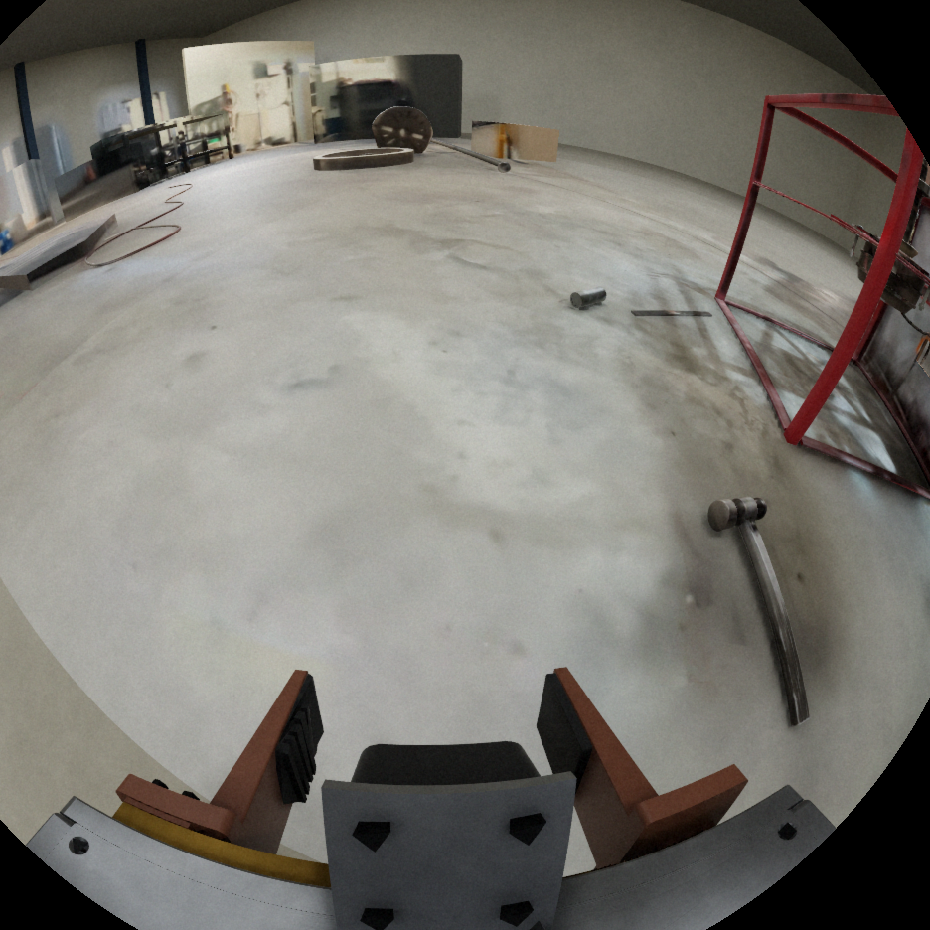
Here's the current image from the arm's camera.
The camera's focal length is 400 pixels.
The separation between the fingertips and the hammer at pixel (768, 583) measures 41.6cm.
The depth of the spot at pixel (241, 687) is 26.4cm.
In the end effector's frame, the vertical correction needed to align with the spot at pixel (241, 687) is 13.8cm down.
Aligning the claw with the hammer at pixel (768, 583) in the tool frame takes 36.8cm right and 8.3cm down.
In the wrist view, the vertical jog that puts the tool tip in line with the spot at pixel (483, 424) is 7.7cm up.
